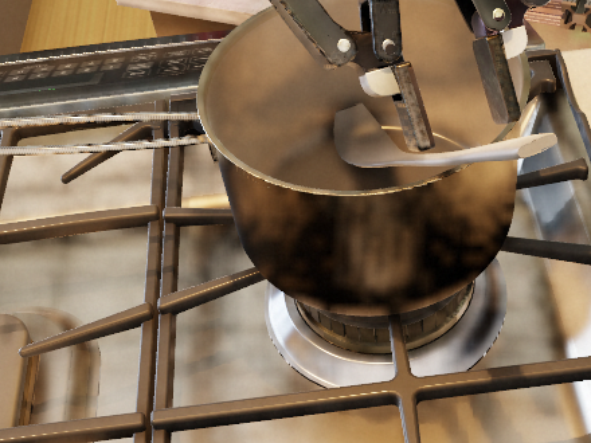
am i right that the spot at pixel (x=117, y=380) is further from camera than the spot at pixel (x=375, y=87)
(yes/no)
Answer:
Yes.
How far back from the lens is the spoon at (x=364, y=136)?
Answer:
62.4 cm.
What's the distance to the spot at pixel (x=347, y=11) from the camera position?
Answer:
57.8 cm.
